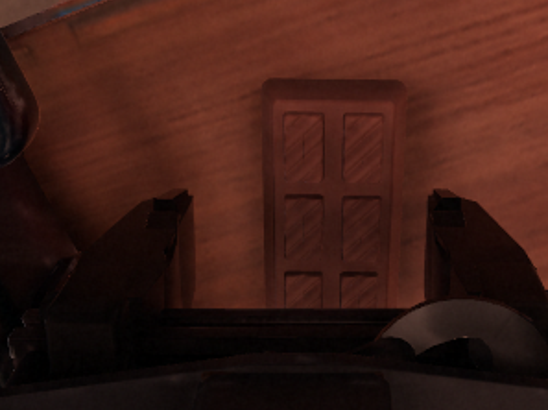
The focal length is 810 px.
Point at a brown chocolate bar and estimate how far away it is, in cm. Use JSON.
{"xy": [323, 242], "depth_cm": 19.6}
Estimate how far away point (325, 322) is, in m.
0.146
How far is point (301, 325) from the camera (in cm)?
14.7
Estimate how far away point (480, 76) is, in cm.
19.3
